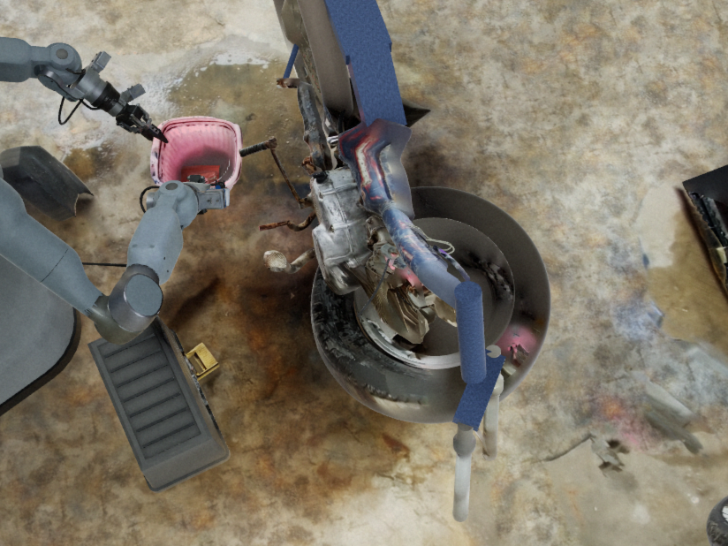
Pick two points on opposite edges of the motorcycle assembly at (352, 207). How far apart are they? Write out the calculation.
Physical span ≈ 32.0 cm
Edge pixels: (315, 253), (409, 139)
Span in the image = √((409 − 315)² + (253 − 139)²) = 148 px
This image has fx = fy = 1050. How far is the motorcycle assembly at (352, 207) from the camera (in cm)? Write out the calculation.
Depth = focal length × physical span / span in the image = 1050 × 32.0 / 148 = 227.0 cm
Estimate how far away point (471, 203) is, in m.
2.518
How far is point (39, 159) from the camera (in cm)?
258.4
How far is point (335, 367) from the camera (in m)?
2.423
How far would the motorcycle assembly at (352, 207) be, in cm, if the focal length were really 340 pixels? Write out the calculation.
Depth = focal length × physical span / span in the image = 340 × 32.0 / 148 = 73.5 cm
